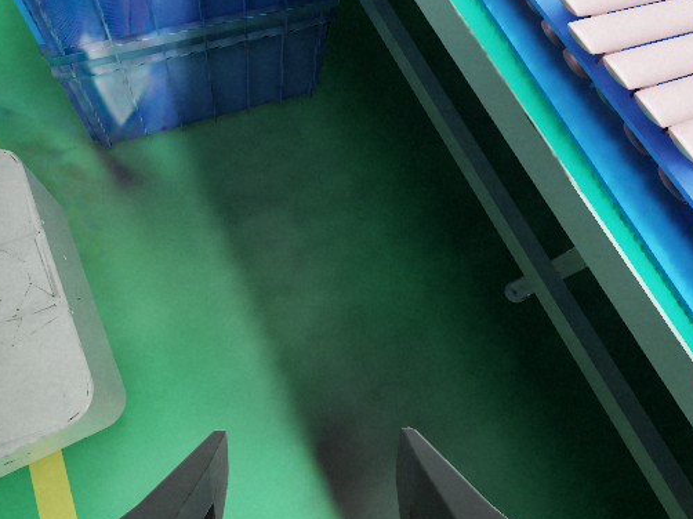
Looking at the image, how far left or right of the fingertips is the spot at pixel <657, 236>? With respect to the gripper tips, the lateral displacement of the spot at pixel <657, 236> is 20.7 centimetres right.
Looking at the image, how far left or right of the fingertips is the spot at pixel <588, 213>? With respect to the gripper tips, the lateral displacement of the spot at pixel <588, 213> is 17.0 centimetres right.
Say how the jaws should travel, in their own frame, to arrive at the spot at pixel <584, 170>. Using the gripper's own axes, the move from the fingertips to the spot at pixel <584, 170> is 17.3 centimetres right, 2.4 centimetres up and 21.6 centimetres forward.
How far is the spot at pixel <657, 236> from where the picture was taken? The camera is separated from the spot at pixel <657, 236> by 27.9 centimetres.
